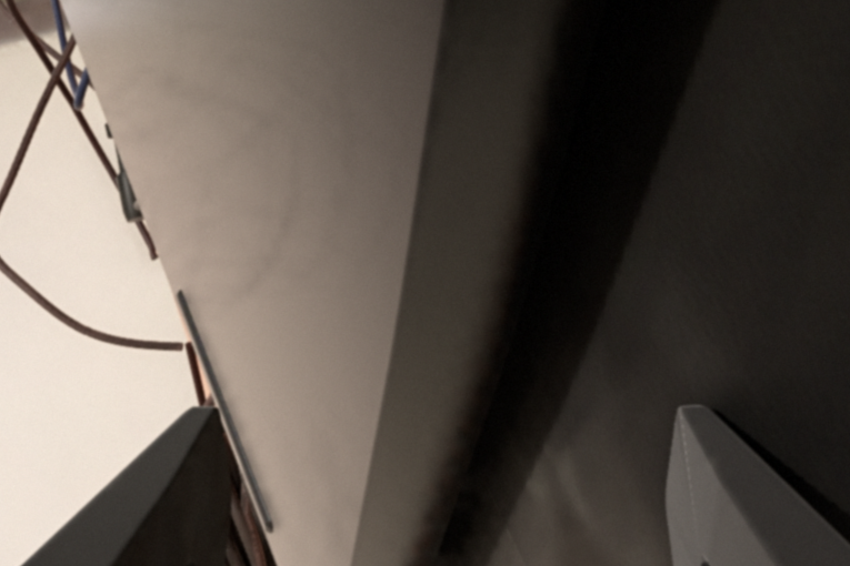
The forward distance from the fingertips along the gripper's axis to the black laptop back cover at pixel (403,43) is one centimetre.
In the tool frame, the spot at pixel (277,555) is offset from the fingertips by four centimetres left, thirteen centimetres down and nine centimetres forward.
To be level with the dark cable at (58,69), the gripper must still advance thirty-seven centimetres.
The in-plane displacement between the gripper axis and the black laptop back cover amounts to zero centimetres left and four centimetres up.
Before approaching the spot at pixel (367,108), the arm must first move one centimetre left and three centimetres up.
